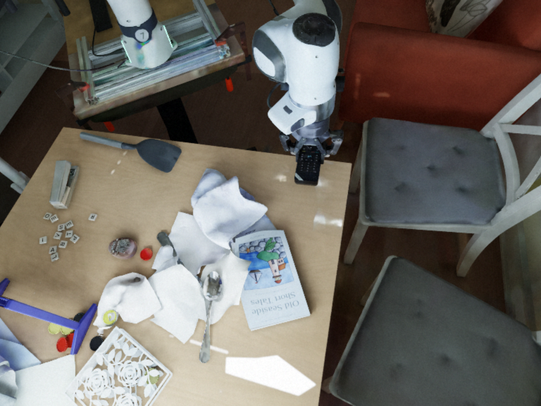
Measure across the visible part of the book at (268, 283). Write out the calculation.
Actual size ≈ 20.2 cm
Endpoints: (254, 232), (280, 323)
Size in the image = √((280 - 254)² + (323 - 232)²) = 95 px
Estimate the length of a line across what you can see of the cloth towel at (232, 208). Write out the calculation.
Actual size ≈ 15.4 cm
Endpoints: (205, 235), (248, 193)
Size in the image = √((248 - 205)² + (235 - 193)²) = 60 px
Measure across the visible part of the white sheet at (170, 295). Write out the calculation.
Actual size ≈ 15.8 cm
Endpoints: (154, 273), (195, 329)
Size in the image = √((195 - 154)² + (329 - 273)²) = 69 px
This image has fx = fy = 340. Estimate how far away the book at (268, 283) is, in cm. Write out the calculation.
Distance = focal length · actual size / size in the image = 340 · 20.2 / 95 = 72.3 cm
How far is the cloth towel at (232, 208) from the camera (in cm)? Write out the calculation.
Distance = focal length · actual size / size in the image = 340 · 15.4 / 60 = 87.3 cm
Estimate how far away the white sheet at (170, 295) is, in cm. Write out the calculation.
Distance = focal length · actual size / size in the image = 340 · 15.8 / 69 = 77.9 cm
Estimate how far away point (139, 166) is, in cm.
98.7
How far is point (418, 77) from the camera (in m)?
1.272
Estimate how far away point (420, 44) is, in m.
1.168
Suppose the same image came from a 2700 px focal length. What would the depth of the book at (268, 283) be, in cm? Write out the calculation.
Distance = focal length · actual size / size in the image = 2700 · 20.2 / 95 = 574.1 cm
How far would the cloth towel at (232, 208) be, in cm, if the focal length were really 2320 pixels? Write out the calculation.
Distance = focal length · actual size / size in the image = 2320 · 15.4 / 60 = 595.5 cm
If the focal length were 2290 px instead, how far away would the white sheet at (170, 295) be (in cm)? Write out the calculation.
Distance = focal length · actual size / size in the image = 2290 · 15.8 / 69 = 524.4 cm
